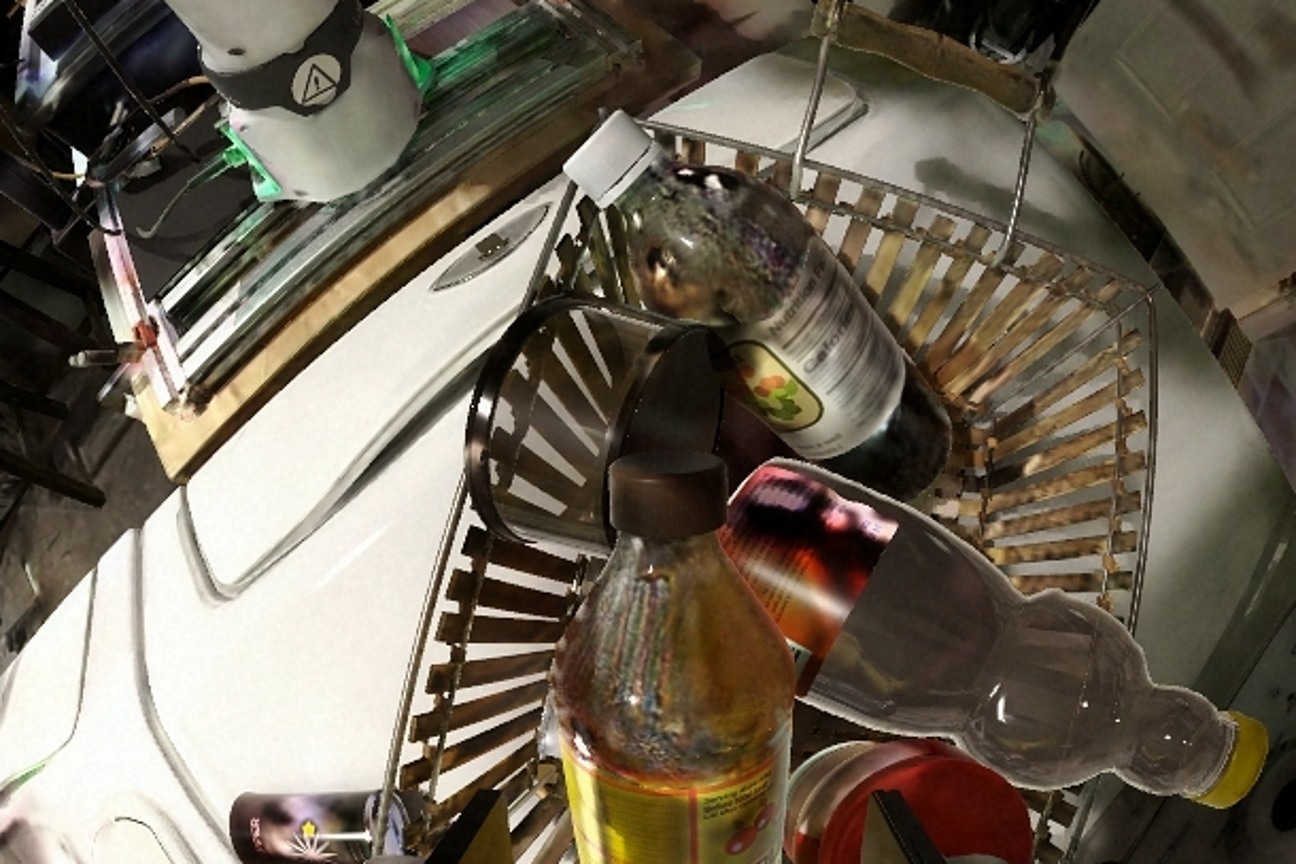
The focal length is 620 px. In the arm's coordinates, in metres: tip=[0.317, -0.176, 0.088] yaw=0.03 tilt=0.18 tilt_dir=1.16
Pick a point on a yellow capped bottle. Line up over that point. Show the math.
Yellow capped bottle: pixel (906, 595)
Spot straight below the gripper: (684, 793)
Gap right in the image: about 0.073 m
Gap up in the image: about 0.047 m
Image right, in the arm's axes = (cos(yaw), sin(yaw)) = (cos(0.03), sin(0.03)) = (1.000, 0.030)
Image up, in the arm's axes = (-sin(yaw), cos(yaw)) = (-0.030, 1.000)
Move = gap right * image right + gap up * image up = 0.073 * (1.000, 0.030) + 0.047 * (-0.030, 1.000) = (0.072, 0.049) m
New position = tip + move = (0.317, -0.176) + (0.072, 0.049) = (0.389, -0.127) m
Distance to move = sqrt(0.072^2 + 0.049^2) = 0.087 m
Lined up to begin with (within 0.02 m)? 0.087 >= 0.02, so no
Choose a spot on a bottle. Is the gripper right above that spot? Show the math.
Bottle: pixel (789, 349)
Spot straight below the gripper: (684, 793)
Gap right in the image: about 0.037 m
Gap up in the image: about 0.129 m
Image right, in the arm's axes = (cos(yaw), sin(yaw)) = (cos(0.03), sin(0.03)) = (1.000, 0.030)
Image up, in the arm's axes = (-sin(yaw), cos(yaw)) = (-0.030, 1.000)
Move = gap right * image right + gap up * image up = 0.037 * (1.000, 0.030) + 0.129 * (-0.030, 1.000) = (0.033, 0.130) m
New position = tip + move = (0.317, -0.176) + (0.033, 0.130) = (0.350, -0.046) m
Distance to move = sqrt(0.033^2 + 0.130^2) = 0.134 m
Lined up (within 0.02 m)? 0.134 >= 0.02, so no
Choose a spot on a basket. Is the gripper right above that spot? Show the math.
Basket: pixel (993, 79)
Spot straight below the gripper: (684, 793)
Gap right in the image: about 0.124 m
Gap up in the image: about 0.238 m
Image right, in the arm's axes = (cos(yaw), sin(yaw)) = (cos(0.03), sin(0.03)) = (1.000, 0.030)
Image up, in the arm's axes = (-sin(yaw), cos(yaw)) = (-0.030, 1.000)
Move = gap right * image right + gap up * image up = 0.124 * (1.000, 0.030) + 0.238 * (-0.030, 1.000) = (0.117, 0.242) m
New position = tip + move = (0.317, -0.176) + (0.117, 0.242) = (0.434, 0.066) m
Distance to move = sqrt(0.117^2 + 0.242^2) = 0.269 m
Lined up (within 0.02 m)? 0.269 >= 0.02, so no
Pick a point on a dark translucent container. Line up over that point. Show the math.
Dark translucent container: pixel (572, 410)
Spot straight below the gripper: (684, 793)
Gap right in the image: about -0.030 m
Gap up in the image: about 0.101 m
Image right, in the arm's axes = (cos(yaw), sin(yaw)) = (cos(0.03), sin(0.03)) = (1.000, 0.030)
Image up, in the arm's axes = (-sin(yaw), cos(yaw)) = (-0.030, 1.000)
Move = gap right * image right + gap up * image up = -0.030 * (1.000, 0.030) + 0.101 * (-0.030, 1.000) = (-0.033, 0.100) m
New position = tip + move = (0.317, -0.176) + (-0.033, 0.100) = (0.284, -0.076) m
Distance to move = sqrt((-0.033)^2 + 0.100^2) = 0.105 m
Lined up to begin with (within 0.02 m)? 0.105 >= 0.02, so no
